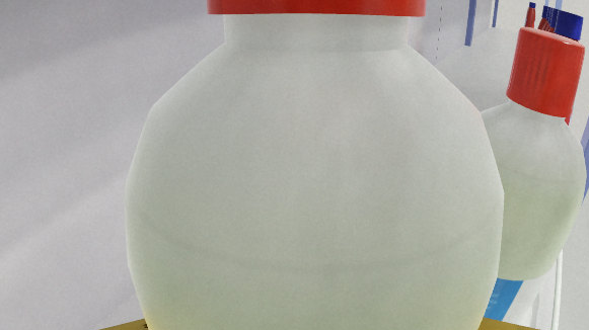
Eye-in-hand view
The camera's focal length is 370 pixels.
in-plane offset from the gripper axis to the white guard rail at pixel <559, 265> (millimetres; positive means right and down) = 201, 81
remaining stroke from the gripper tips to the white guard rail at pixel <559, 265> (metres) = 0.127
